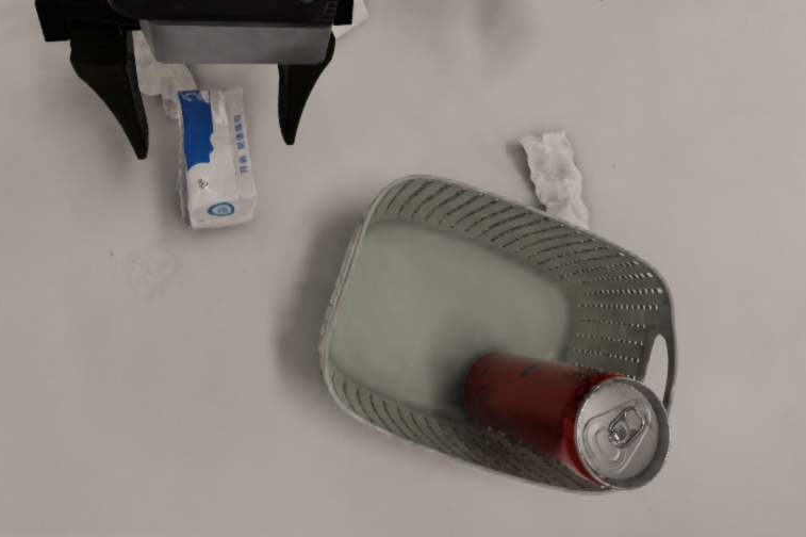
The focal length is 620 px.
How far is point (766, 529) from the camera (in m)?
0.487
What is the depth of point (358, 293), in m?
0.441
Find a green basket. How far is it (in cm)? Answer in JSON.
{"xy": [418, 318], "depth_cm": 44.6}
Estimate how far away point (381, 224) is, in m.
0.451
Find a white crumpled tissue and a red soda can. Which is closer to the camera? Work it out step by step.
White crumpled tissue: pixel (559, 173), depth ≈ 48.5 cm
Red soda can: pixel (531, 416), depth ≈ 34.4 cm
Depths: 34.4 < 48.5
Answer: red soda can
